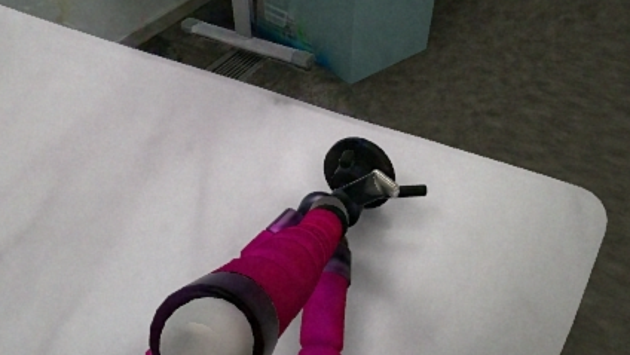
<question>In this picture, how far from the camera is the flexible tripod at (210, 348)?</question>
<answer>roughly 5.7 centimeters</answer>
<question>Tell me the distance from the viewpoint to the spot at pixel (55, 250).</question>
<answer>roughly 21.9 centimeters</answer>
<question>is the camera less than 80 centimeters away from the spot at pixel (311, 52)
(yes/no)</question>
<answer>no</answer>
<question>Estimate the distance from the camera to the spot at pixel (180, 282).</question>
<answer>roughly 20.6 centimeters</answer>
